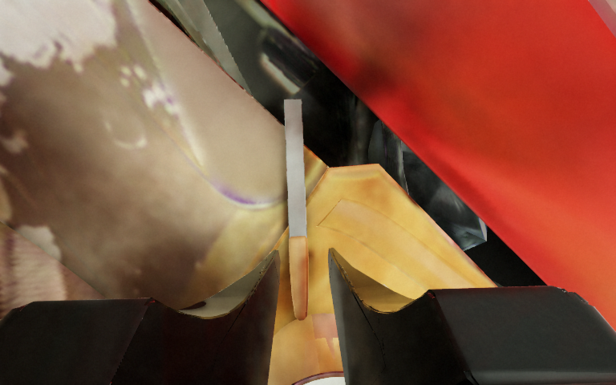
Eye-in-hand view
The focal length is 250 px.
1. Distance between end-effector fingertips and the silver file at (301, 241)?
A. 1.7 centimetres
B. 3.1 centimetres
A
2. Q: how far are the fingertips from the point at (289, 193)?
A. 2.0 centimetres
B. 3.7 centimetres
B
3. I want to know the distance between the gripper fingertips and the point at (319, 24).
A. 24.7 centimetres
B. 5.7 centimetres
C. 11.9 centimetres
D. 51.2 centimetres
C
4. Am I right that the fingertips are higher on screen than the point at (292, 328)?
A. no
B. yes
B
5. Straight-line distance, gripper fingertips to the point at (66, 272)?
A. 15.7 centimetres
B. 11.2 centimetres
A
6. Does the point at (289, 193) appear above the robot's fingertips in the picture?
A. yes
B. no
A
